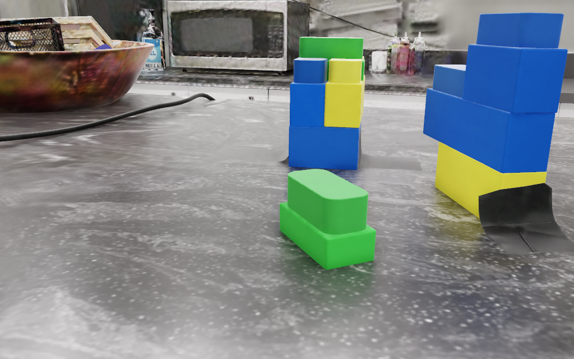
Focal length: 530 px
What's the depth to the brown wooden bowl at (116, 68)? Tell me briefly. Answer: The brown wooden bowl at (116, 68) is at a depth of 0.761 metres.
What's the depth to the blue brick at (302, 152)? Tell me briefly. Answer: The blue brick at (302, 152) is at a depth of 0.481 metres.
What's the depth to the large blue block at (490, 139)? Tell me briefly. Answer: The large blue block at (490, 139) is at a depth of 0.344 metres.
What's the depth to the spot at pixel (204, 242)? Tell me briefly. Answer: The spot at pixel (204, 242) is at a depth of 0.318 metres.
What's the depth to the spot at pixel (539, 328)? Tell me briefly. Answer: The spot at pixel (539, 328) is at a depth of 0.230 metres.
What's the depth to the spot at pixel (126, 45)? Tell me briefly. Answer: The spot at pixel (126, 45) is at a depth of 0.951 metres.
